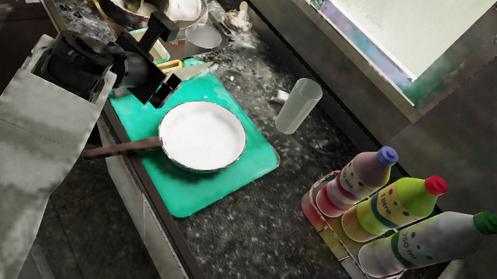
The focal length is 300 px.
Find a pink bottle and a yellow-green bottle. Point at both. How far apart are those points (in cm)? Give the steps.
Pink bottle: at (337, 199), depth ≈ 60.3 cm
Yellow-green bottle: at (404, 197), depth ≈ 51.3 cm
Difference in the image plane ≈ 9.1 cm
Depth difference = 60.3 - 51.3 = 9.0 cm
Straight-line distance = √(difference in the image plane² + depth difference²) = √(9.1² + 9.0²) = 12.8 cm
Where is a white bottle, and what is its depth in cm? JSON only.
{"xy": [431, 247], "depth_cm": 46.8}
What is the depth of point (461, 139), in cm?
62.3
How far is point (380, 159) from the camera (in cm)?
48.8
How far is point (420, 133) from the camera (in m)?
0.686
